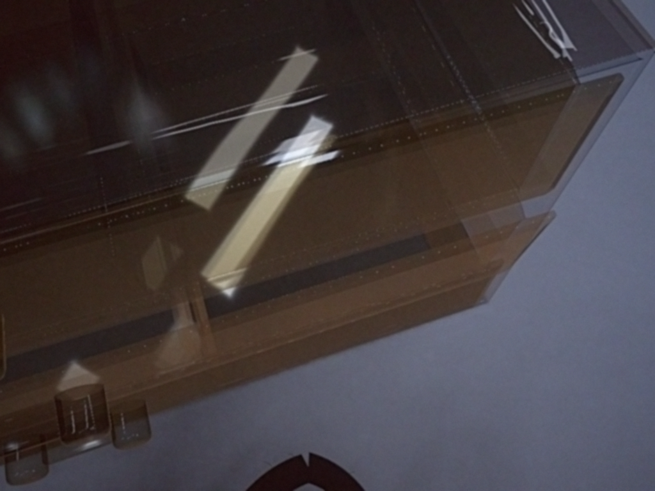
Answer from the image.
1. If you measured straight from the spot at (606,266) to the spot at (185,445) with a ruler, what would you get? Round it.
around 14 centimeters
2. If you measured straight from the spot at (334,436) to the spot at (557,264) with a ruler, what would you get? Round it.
around 9 centimeters
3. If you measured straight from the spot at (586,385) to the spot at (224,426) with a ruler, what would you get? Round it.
around 10 centimeters
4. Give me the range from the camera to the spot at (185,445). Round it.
around 16 centimeters
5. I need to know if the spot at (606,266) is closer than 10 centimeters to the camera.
no
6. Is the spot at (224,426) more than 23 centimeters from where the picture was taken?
no
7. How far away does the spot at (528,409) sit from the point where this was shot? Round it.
around 16 centimeters
